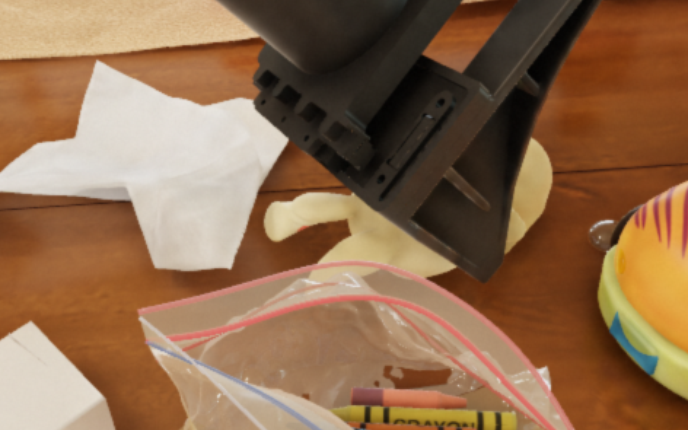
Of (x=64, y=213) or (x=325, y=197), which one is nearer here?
(x=325, y=197)

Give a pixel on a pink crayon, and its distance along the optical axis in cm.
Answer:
(368, 397), 28.9 cm

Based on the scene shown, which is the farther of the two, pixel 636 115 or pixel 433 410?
pixel 636 115

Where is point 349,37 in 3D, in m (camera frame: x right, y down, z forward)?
(0.002, -0.057, 0.242)

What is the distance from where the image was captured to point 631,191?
375mm

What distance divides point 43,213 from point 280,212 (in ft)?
0.472

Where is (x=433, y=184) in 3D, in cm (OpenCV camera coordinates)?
(2.8, -0.9, 23.6)

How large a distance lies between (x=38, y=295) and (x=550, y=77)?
9.71 inches

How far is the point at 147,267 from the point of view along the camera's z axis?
356 millimetres

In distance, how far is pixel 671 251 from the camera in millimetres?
280

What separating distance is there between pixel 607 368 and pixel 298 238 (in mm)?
149

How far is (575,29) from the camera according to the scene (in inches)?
9.38

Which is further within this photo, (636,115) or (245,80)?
(245,80)

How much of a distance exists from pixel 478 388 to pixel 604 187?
135mm

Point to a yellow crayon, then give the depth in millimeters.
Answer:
[435, 419], 281 millimeters

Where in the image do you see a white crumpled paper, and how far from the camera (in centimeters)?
(127, 152), 39.8 centimeters

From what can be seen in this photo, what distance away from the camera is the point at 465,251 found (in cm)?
28.5

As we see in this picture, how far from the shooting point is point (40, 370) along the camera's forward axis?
270mm

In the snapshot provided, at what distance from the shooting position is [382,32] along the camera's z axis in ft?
0.803

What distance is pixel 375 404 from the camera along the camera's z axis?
28.9cm
